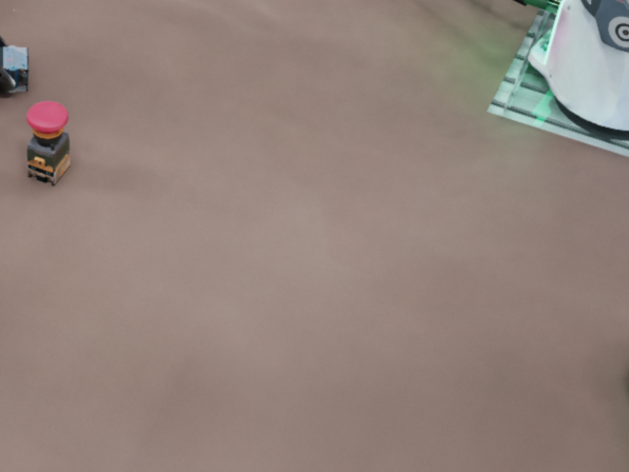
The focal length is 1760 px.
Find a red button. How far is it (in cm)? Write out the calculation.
Location: (48, 148)
Endpoints: (47, 101), (49, 182)
Apparent span = √((49 - 47)² + (182 - 101)²) = 81 px
Physical span ≈ 7.9 cm
Depth = focal length · physical span / apparent span = 1760 · 7.9 / 81 = 171.7 cm
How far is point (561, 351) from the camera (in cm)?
151.3
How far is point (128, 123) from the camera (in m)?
1.712
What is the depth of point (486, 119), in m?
1.729
